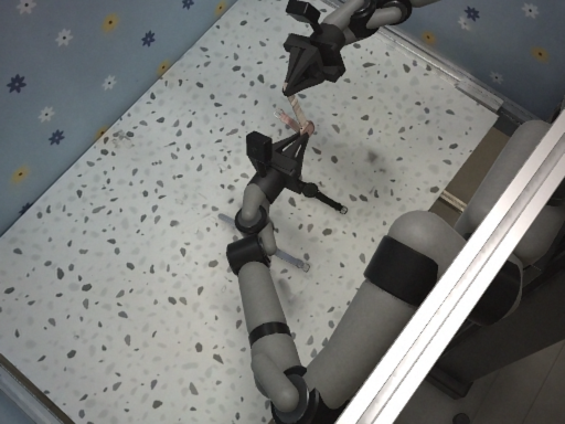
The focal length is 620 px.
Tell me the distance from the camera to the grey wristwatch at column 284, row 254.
about 1.29 m
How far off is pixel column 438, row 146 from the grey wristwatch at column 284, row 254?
about 0.43 m
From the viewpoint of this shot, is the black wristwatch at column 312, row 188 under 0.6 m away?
no
